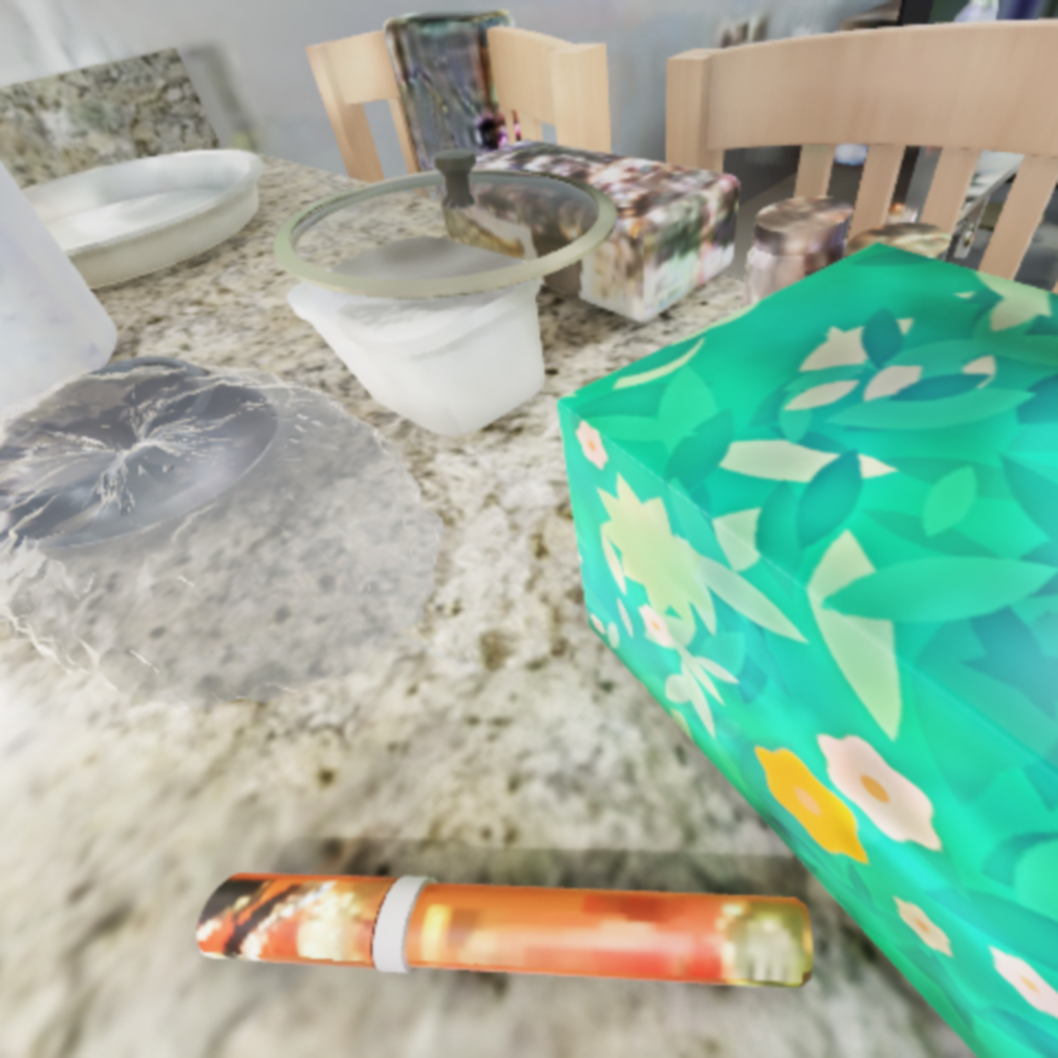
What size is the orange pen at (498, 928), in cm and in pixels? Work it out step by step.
Physical span ≈ 13.7 cm
Edge pixels: (200, 915), (810, 942)
Apparent span = √((810 - 200)² + (942 - 915)²) = 611 px
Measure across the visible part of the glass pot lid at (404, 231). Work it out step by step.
Physical span ≈ 16.7 cm
Edge pixels: (273, 253), (608, 197)
Apparent span = √((608 - 273)² + (253 - 197)²) = 340 px
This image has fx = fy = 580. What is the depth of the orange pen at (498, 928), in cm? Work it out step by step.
Depth = focal length × physical span / apparent span = 580 × 13.7 / 611 = 13.0 cm
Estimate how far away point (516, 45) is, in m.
0.537
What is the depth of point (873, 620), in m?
0.085
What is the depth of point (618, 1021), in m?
0.129
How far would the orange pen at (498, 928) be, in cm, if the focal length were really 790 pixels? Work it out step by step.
Depth = focal length × physical span / apparent span = 790 × 13.7 / 611 = 17.7 cm
